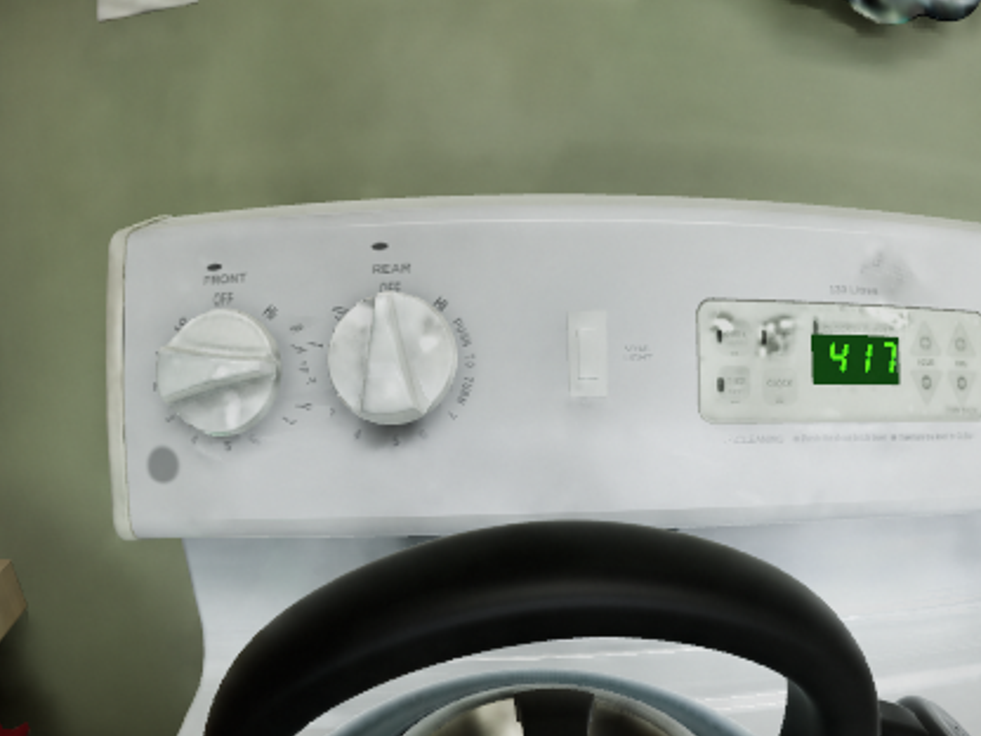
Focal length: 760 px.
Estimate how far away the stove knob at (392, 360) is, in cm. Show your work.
True size ≈ 5.1 cm
Opposite edges: (392, 293), (392, 424)
Size in pixels = 424 - 293 = 131 px
Depth = focal length × true size / size in pixels = 760 × 5.1 / 131 = 29.6 cm
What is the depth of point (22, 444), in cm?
44.9
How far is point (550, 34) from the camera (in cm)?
37.9
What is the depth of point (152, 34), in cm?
35.3
